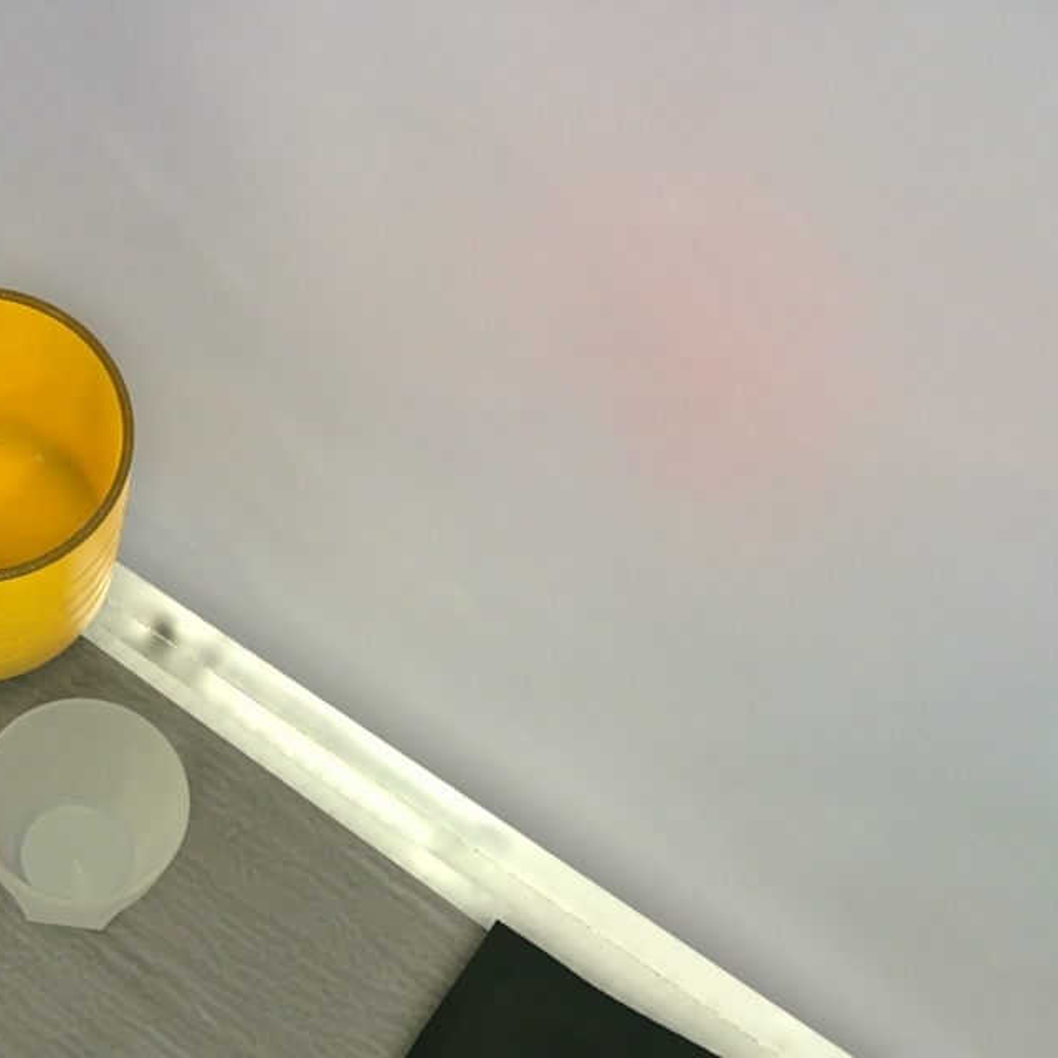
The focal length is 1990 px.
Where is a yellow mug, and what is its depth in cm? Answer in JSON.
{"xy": [20, 538], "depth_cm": 60.6}
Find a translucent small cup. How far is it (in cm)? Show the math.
Pixel: (50, 834)
Opposite edges: (8, 725), (148, 889)
Span in the image = √((148 − 8)² + (889 − 725)²) = 216 px
True span ≈ 5.7 cm
Depth = focal length × true span ÷ span in the image = 1990 × 5.7 ÷ 216 = 52.5 cm
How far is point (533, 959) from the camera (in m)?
0.568
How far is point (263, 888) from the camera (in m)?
0.574
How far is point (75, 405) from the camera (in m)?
0.582
